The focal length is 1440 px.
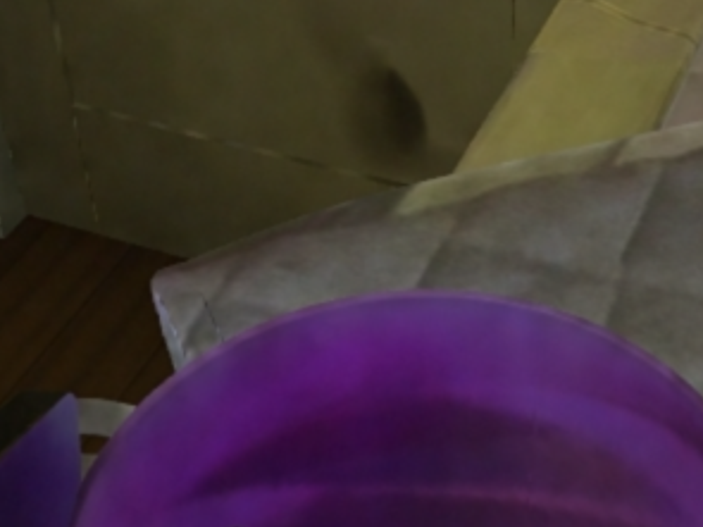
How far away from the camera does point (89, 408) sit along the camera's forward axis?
1.288 ft

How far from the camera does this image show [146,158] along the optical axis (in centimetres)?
176.1

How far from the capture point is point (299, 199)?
1693mm

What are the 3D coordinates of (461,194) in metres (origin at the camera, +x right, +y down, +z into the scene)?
(0.033, -0.021, 0.432)

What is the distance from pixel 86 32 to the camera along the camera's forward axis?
5.510ft

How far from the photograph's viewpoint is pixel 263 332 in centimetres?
17.8

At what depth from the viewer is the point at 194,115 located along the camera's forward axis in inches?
66.61

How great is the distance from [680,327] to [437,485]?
20.9cm

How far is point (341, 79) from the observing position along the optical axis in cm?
155.8

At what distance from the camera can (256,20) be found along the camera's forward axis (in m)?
1.557

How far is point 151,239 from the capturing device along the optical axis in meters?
1.857

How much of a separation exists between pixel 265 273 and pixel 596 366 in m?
0.230

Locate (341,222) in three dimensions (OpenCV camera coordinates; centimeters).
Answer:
(-0.3, -1.2, 42.0)

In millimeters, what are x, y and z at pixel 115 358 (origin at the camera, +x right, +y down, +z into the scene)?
(-278, 113, 1730)
